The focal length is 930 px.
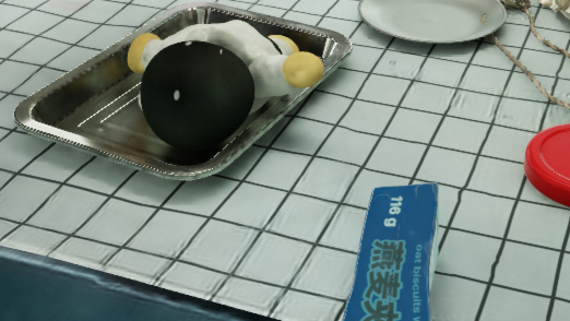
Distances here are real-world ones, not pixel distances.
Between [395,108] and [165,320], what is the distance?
0.912 feet

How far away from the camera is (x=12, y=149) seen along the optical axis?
67.9cm

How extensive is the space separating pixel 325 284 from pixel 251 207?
0.297 ft

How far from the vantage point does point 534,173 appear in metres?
0.62

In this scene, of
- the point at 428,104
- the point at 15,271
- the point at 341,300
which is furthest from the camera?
the point at 428,104

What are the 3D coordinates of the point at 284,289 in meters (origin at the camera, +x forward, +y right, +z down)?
(0.544, 0.000, 0.076)

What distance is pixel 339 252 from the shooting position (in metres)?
0.57

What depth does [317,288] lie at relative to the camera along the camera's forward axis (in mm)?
543

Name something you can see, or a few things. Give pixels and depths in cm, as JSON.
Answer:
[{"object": "plush toy", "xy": [200, 113], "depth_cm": 62.5}, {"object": "red disc", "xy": [567, 170], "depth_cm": 61.5}, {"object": "blue cookie box", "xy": [381, 295], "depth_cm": 46.6}, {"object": "plate", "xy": [427, 9], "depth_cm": 86.9}]

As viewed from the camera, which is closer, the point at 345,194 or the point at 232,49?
the point at 345,194

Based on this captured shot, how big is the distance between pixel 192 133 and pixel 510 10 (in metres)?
0.38

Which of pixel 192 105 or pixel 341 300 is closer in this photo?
pixel 341 300

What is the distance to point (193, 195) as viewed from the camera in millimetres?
626

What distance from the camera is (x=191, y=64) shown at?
0.62 metres

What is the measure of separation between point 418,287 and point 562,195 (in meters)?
0.18

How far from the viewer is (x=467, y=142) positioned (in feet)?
2.22

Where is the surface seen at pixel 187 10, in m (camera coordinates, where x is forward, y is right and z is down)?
(0.831, -0.086, -0.133)

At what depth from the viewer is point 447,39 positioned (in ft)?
2.66
